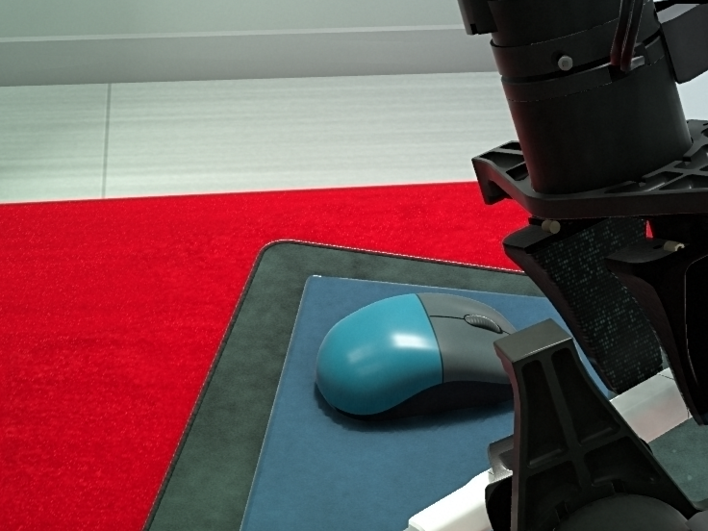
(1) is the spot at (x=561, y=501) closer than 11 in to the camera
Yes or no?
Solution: No.
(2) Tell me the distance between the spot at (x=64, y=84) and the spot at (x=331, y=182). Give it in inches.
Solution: 16.9 in.
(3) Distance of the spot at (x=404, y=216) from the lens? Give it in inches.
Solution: 40.3 in.
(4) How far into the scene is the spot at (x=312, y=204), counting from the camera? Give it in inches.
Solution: 40.6 in.
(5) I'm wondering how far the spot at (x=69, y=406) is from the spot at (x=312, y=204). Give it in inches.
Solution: 8.0 in.
